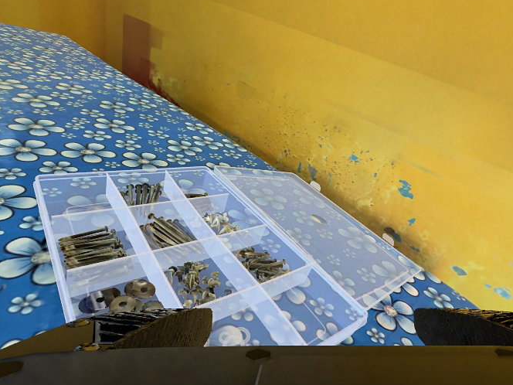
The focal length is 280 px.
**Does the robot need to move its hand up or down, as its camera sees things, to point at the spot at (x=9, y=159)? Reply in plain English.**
To line up on the spot at (x=9, y=159), the camera view shows the gripper should go up.

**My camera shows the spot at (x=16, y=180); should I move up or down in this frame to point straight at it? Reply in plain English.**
In the camera picture, the jaws need to travel toward the spot at (x=16, y=180) by going up.

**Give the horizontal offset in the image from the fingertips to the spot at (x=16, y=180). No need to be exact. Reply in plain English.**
The left/right gap between the gripper fingers and the spot at (x=16, y=180) measures 30cm to the left.

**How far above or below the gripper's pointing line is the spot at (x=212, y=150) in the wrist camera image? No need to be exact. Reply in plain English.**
According to the wrist camera, the spot at (x=212, y=150) sits relative to the claw's center line at 20cm up.

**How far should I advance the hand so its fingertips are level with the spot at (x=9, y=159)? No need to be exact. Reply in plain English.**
Along the tool axis, the spot at (x=9, y=159) sits beyond the tool tip by 16cm.

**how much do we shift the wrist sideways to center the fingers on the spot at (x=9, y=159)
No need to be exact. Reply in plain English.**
The lateral shift required before the jaws line up with the spot at (x=9, y=159) is 34cm to the left.

